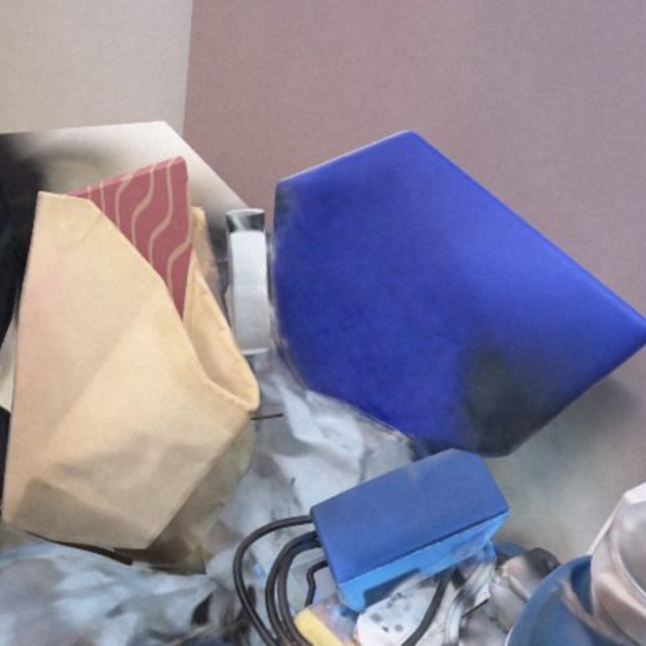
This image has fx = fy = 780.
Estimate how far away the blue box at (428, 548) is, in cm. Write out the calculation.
Actual size ≈ 10.7 cm
Edges: (335, 583), (503, 521)
Size in the image = sqrt((503 - 335)^2 + (583 - 521)^2) = 179 px
Distance from the camera = focal length * actual size / size in the image = 780 * 10.7 / 179 = 46.6 cm
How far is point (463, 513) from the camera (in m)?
0.455
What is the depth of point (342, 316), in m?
0.532
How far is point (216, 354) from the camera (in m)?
0.454
